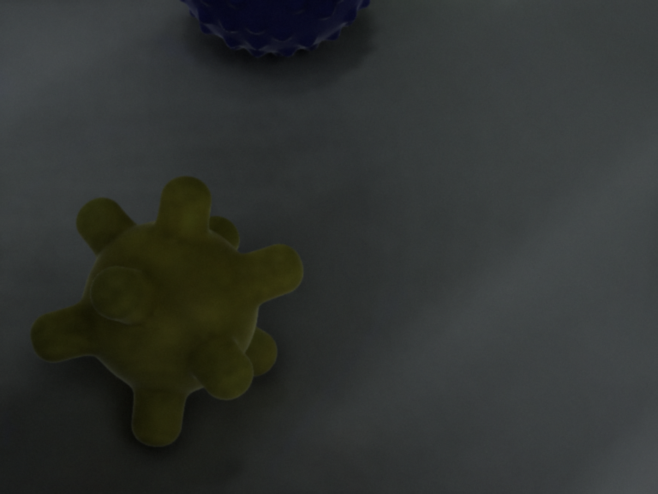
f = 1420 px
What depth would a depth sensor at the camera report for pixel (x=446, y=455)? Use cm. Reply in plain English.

Estimated at 40.4 centimeters.

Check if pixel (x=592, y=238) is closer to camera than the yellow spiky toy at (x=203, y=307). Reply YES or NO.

NO.

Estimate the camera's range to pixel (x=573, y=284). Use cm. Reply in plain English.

Depth: 46.0 centimeters.

